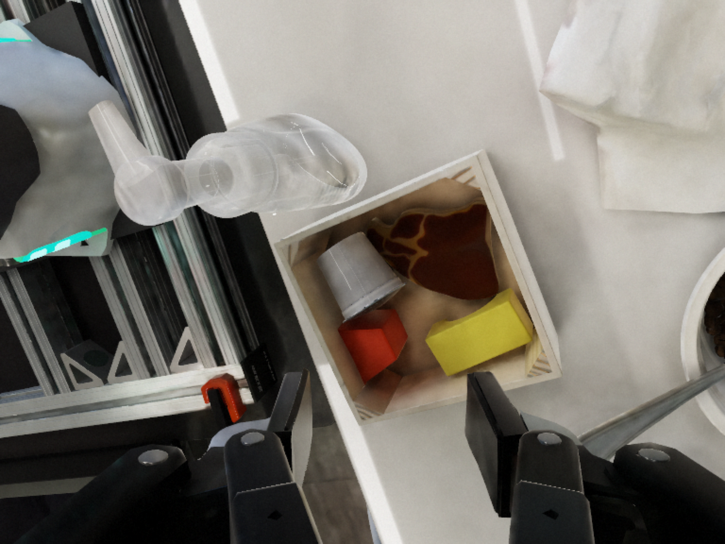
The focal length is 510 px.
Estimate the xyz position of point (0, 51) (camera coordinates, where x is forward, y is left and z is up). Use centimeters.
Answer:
(34.5, 24.5, 14.9)

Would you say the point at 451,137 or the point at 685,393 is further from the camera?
the point at 451,137

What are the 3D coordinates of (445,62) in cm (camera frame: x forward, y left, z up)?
(31.4, -5.1, 12.9)

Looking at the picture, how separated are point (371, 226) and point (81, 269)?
319 mm

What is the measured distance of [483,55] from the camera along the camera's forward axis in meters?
0.307

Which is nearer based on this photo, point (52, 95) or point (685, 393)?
point (685, 393)

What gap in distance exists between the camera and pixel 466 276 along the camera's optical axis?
1.097 feet

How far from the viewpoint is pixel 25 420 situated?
1.745 feet

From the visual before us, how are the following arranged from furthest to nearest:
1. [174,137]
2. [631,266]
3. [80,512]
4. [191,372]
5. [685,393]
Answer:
[191,372] → [174,137] → [631,266] → [685,393] → [80,512]

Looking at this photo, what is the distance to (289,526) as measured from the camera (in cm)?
7.7

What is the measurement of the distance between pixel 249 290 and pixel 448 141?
22.0 cm

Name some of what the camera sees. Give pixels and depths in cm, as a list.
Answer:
- metal spoon (603, 436): 26.4 cm
- clear bottle (311, 180): 26.9 cm
- red block (379, 330): 33.1 cm
- yellow block (483, 335): 32.1 cm
- toy steak (417, 241): 33.7 cm
- coffee pod (356, 254): 32.5 cm

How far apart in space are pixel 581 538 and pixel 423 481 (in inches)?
13.95

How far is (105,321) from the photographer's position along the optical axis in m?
0.506

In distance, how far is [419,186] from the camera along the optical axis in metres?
0.277

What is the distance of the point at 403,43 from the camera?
31.8 cm

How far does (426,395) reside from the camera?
32.8 centimetres

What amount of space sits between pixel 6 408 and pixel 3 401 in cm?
1.1
